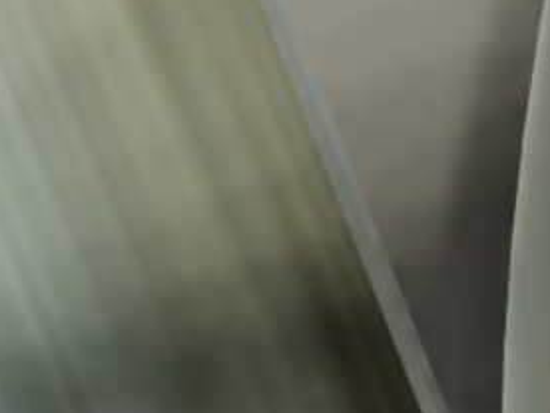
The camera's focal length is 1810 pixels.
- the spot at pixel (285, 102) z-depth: 0.184 m
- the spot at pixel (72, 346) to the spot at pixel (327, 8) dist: 0.042 m
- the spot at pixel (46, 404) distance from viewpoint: 0.181 m
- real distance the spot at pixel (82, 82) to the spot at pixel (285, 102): 0.021 m
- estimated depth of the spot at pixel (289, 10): 0.174 m
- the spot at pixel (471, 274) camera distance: 0.179 m
